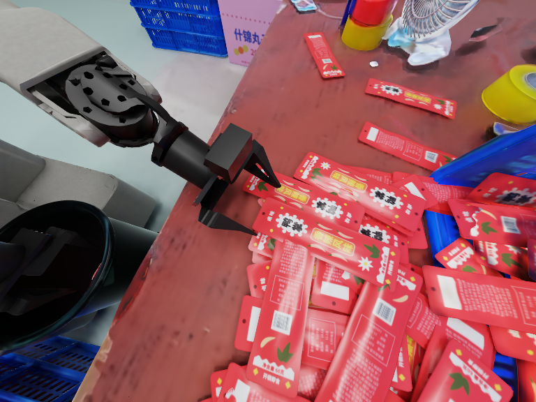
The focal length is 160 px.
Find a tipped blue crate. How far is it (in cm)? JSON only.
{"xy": [460, 173], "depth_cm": 27.7}
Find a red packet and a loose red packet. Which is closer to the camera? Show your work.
Red packet: pixel (345, 254), depth ≈ 24.3 cm
Loose red packet: pixel (329, 59), depth ≈ 48.0 cm
Comparison: 24.3 < 48.0
Closer to the camera: red packet
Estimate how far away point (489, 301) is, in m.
0.222
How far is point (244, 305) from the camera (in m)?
0.246
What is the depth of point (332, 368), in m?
0.205
